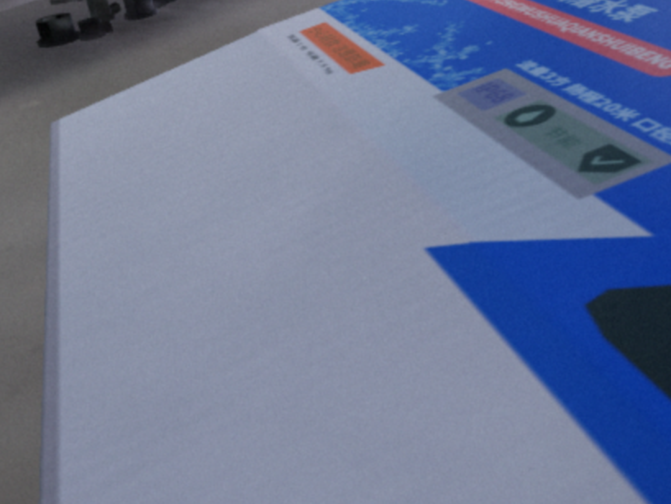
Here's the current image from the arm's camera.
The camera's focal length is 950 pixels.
1. camera distance: the point at 117,263 less than the point at 150,442?
nope
2. Quick check: how far is the point at 379,317 from the point at 150,442? Report lengths in m. Digits only.
0.058
3. The point at 583,449 and the point at 366,357: which is further from the camera?
point at 366,357
4. Is the point at 647,401 in excess of 0.12 m from the lens?
yep
